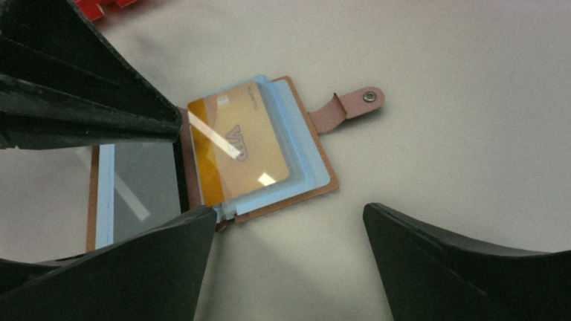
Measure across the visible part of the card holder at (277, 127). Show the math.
True size ≈ 12.0 cm
Edges: (216, 160), (383, 102)
Size in pixels = √((383 − 216)² + (160 − 102)²) = 177 px
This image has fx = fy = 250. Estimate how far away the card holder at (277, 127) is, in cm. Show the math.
Distance from the camera = focal length × true size / size in pixels = 250 × 12.0 / 177 = 16.9 cm
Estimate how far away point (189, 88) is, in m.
0.221
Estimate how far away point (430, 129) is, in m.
0.176
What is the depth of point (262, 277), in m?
0.145
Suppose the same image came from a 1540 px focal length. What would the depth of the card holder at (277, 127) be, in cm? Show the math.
Distance from the camera = focal length × true size / size in pixels = 1540 × 12.0 / 177 = 104.4 cm
